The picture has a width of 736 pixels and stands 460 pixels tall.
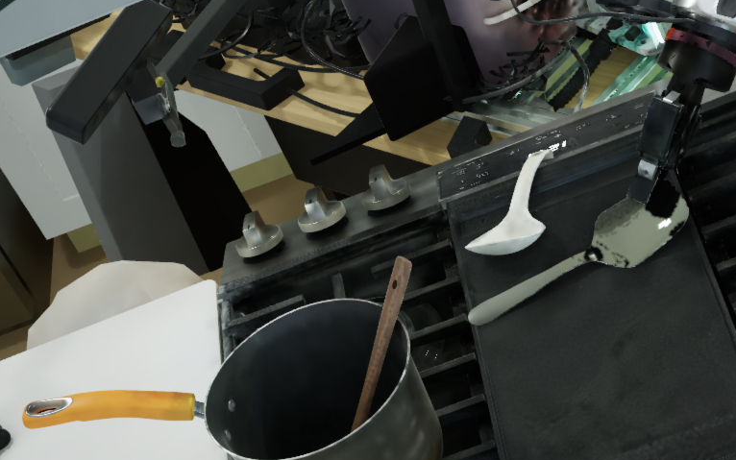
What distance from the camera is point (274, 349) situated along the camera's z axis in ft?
5.711

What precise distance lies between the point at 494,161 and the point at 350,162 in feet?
2.501

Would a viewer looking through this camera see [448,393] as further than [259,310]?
No

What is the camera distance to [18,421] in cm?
203.3

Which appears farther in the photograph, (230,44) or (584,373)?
(230,44)

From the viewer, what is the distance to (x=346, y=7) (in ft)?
8.278

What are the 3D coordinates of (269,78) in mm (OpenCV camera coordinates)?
(-136, -209, 2645)

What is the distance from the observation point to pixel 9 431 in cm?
202.6

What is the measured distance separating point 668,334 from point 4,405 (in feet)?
2.449

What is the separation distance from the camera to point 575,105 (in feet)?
7.903

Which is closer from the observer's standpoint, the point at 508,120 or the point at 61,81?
the point at 508,120

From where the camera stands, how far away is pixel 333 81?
8.700 ft

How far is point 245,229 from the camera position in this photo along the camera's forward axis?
6.792ft

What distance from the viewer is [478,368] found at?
179.8 cm

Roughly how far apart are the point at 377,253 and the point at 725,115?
38.7 cm

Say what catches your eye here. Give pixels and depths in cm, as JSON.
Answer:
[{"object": "silver utensil", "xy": [619, 236], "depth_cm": 183.7}, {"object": "black griddle plate", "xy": [561, 384], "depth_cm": 172.8}, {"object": "white ladle", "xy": [508, 239], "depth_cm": 185.1}]

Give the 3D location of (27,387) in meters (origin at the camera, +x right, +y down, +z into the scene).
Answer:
(-0.366, 0.169, 2.071)

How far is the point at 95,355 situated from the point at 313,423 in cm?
37.1
